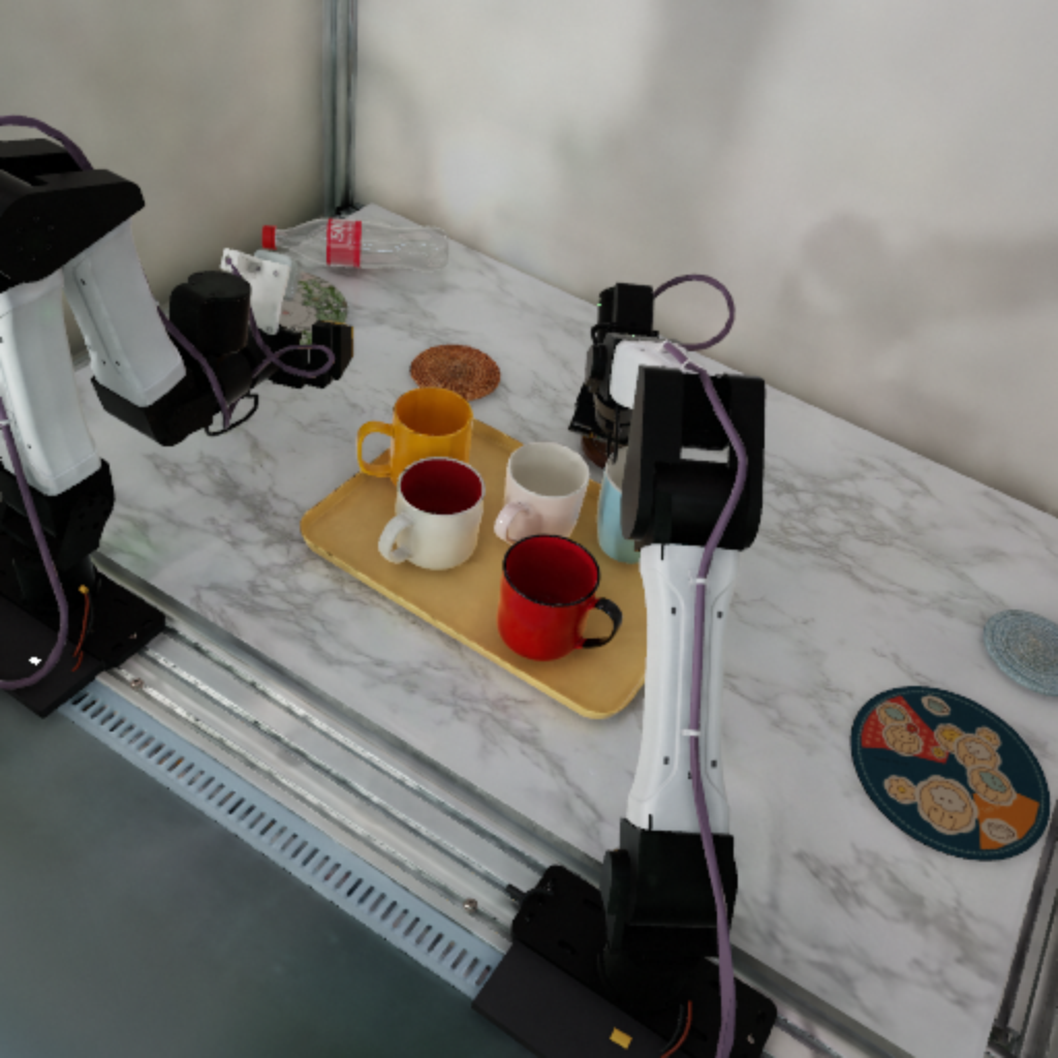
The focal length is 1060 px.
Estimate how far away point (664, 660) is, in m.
0.731
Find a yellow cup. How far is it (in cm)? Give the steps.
Position in the image: (426, 420)
Edges: (355, 451), (473, 417)
Size in the image = √((473 − 355)² + (451 − 417)²) = 123 px
Real size ≈ 12.5 cm
Depth = focal length × real size ÷ size in the image = 1060 × 12.5 ÷ 123 = 107.7 cm
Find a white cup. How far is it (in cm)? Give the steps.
Position in the image: (455, 503)
Edges: (423, 568), (443, 457)
Size in the image = √((443 − 423)² + (568 − 457)²) = 113 px
Real size ≈ 11.3 cm
Depth = focal length × real size ÷ size in the image = 1060 × 11.3 ÷ 113 = 106.0 cm
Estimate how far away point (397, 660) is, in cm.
98.5
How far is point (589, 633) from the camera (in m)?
1.031
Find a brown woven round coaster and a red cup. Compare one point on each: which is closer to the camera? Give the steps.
Brown woven round coaster: at (451, 372), depth ≈ 128.9 cm
Red cup: at (552, 614), depth ≈ 94.4 cm
Comparison: 94.4 < 128.9
Closer: red cup
